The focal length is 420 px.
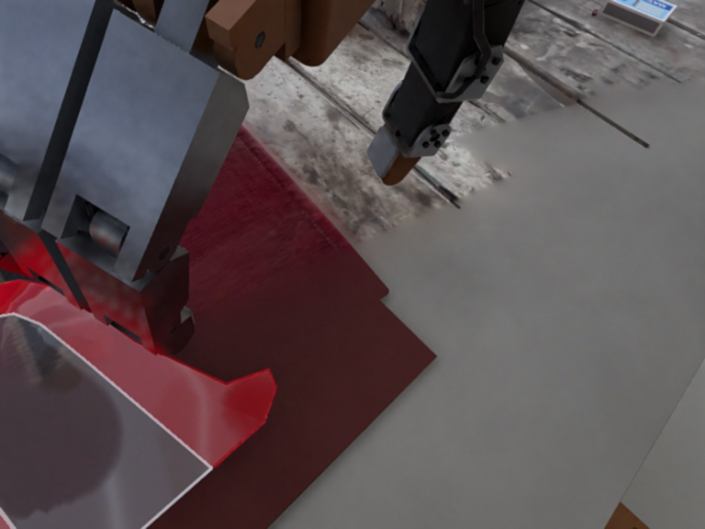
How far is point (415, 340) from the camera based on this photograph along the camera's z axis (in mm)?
267

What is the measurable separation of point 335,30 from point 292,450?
20.1 cm

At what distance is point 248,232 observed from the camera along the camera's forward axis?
0.30 m

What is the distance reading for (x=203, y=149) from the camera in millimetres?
119

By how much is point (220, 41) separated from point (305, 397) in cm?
19.3

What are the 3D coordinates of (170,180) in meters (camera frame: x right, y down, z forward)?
(-0.049, -0.023, 0.114)

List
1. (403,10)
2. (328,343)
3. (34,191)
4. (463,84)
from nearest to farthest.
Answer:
(34,191), (463,84), (328,343), (403,10)

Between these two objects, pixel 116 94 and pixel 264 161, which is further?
pixel 264 161

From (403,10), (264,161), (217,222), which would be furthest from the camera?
(403,10)

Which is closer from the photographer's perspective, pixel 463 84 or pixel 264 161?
pixel 463 84

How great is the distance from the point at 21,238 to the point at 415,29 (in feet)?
0.63

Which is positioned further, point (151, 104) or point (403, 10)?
point (403, 10)

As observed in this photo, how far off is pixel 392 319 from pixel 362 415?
2.50 inches

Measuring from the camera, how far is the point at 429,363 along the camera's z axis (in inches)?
10.24

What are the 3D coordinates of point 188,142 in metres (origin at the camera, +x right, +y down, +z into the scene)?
(-0.043, -0.032, 0.111)

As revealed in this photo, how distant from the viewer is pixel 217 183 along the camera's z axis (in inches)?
12.78

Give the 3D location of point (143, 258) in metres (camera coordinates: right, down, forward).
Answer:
(-0.060, -0.002, 0.123)

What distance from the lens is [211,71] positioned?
105 millimetres

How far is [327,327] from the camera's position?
0.27 metres

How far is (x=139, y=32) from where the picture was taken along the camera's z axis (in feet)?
0.35

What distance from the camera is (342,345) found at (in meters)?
0.26

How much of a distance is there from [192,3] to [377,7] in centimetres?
41.9
